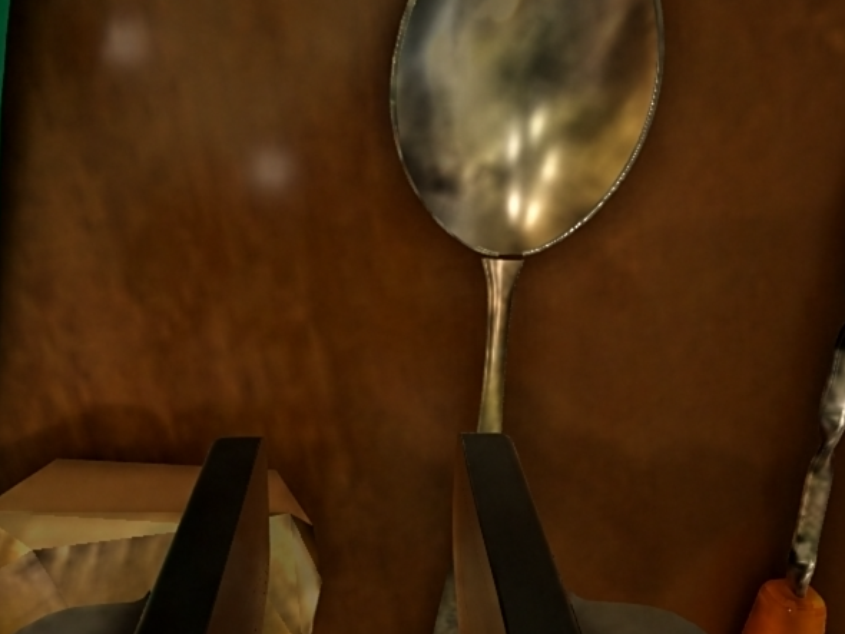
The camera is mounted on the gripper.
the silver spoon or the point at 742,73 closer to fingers closer: the silver spoon
